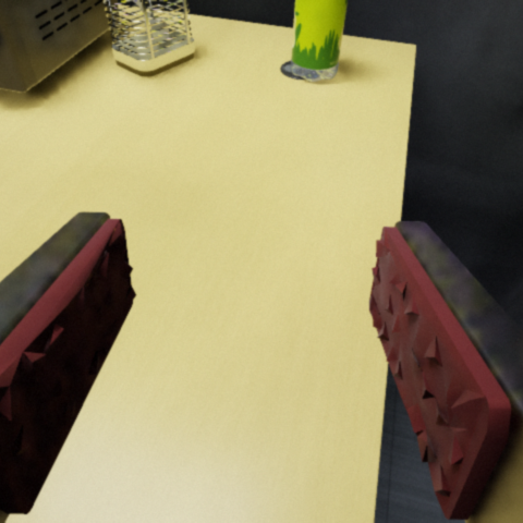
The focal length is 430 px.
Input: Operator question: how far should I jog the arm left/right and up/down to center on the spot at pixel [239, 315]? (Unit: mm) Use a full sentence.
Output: For a straight-on approach to the spot at pixel [239, 315], shift the end effector 20 millimetres left and 154 millimetres down.
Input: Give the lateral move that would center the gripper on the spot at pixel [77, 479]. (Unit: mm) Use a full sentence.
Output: With respect to the gripper tips, the lateral displacement of the spot at pixel [77, 479] is 108 millimetres left.
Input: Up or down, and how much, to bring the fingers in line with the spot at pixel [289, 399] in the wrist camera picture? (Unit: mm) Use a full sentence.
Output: Relative to where the jaws point in the wrist view, the spot at pixel [289, 399] is 178 millimetres down.
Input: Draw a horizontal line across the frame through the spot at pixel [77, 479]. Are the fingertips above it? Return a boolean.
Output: True.
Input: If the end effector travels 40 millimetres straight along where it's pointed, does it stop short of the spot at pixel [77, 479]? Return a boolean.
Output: true
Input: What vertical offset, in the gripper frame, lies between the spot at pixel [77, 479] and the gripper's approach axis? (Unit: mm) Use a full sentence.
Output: In the eye-in-hand camera, the up/down gap between the gripper's aim and the spot at pixel [77, 479] is 192 millimetres down.
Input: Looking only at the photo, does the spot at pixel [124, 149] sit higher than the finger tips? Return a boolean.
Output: True.
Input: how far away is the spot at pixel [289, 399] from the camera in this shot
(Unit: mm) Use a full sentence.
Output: The spot at pixel [289, 399] sits 285 millimetres from the camera.
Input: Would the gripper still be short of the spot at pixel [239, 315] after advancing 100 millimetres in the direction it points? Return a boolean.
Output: true
